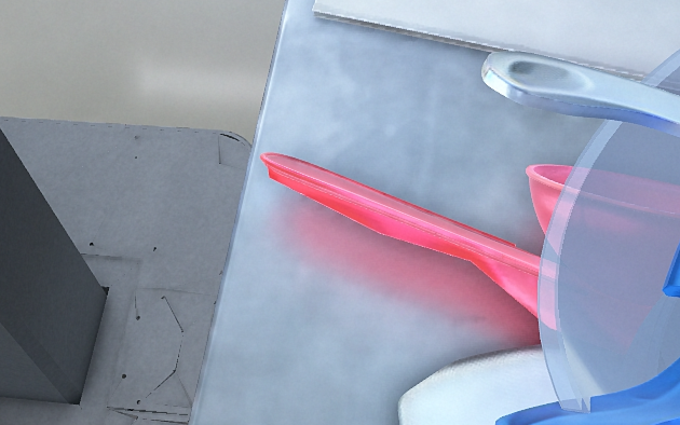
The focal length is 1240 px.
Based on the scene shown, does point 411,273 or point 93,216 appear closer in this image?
point 411,273

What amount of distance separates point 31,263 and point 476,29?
0.571m

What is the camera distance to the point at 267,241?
0.531 metres

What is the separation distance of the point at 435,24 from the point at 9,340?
0.591 meters

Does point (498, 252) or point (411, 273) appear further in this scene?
point (411, 273)

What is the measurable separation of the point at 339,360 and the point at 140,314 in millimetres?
719

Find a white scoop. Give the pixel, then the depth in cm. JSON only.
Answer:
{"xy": [676, 114], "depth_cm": 29.8}

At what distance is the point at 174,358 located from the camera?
116.5cm

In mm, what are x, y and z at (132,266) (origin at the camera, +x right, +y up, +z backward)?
(-205, -54, -1222)

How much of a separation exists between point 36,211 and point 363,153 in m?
0.547

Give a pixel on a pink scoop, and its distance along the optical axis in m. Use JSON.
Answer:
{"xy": [429, 225], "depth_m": 0.487}

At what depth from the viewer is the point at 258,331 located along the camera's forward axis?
51.1 centimetres

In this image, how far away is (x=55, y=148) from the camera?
4.264ft

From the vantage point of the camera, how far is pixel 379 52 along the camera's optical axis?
573 mm

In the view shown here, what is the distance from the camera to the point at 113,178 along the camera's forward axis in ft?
4.173

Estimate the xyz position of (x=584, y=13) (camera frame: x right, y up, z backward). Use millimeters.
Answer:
(112, 91, -565)

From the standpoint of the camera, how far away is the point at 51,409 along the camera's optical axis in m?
1.158

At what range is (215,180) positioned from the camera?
1257 mm

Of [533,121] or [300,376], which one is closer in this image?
[300,376]
